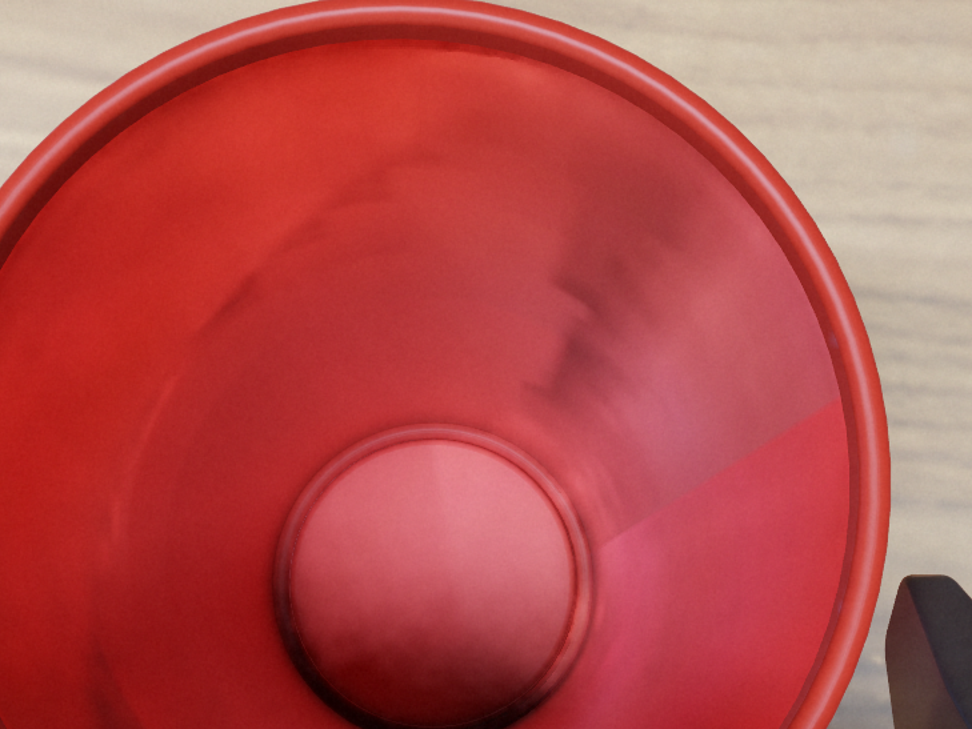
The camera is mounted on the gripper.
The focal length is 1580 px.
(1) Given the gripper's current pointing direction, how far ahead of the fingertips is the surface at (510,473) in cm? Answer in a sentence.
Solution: The forward distance from the fingertips along the approach axis to the surface at (510,473) is 9 centimetres.
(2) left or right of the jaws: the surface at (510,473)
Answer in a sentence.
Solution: Relative to the end effector, the surface at (510,473) falls on the right.
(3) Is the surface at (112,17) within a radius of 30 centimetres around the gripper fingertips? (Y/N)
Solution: Y
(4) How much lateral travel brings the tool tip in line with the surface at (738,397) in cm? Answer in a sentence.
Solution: Centering the tool tip on the surface at (738,397) calls for a sideways translation of 3 centimetres to the right.
